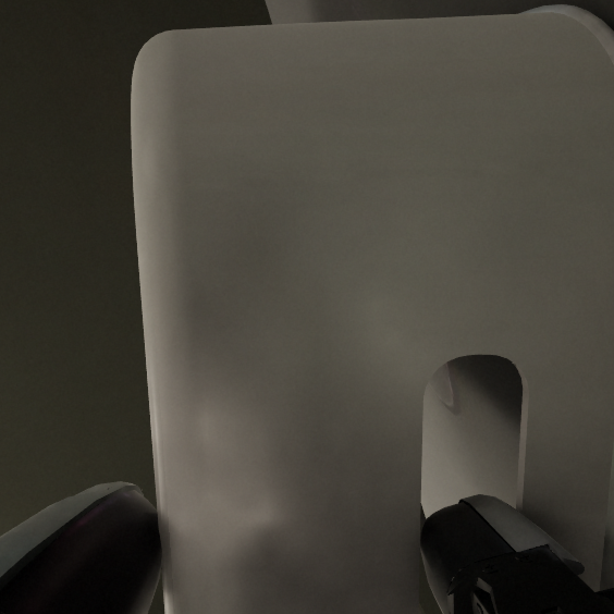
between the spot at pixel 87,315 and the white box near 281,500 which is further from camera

spot at pixel 87,315

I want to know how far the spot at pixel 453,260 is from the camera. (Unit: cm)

10.7

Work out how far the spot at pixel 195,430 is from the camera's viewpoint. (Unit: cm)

10.9

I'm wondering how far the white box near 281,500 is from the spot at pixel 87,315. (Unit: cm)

115.4

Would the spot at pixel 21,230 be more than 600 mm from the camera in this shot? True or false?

True

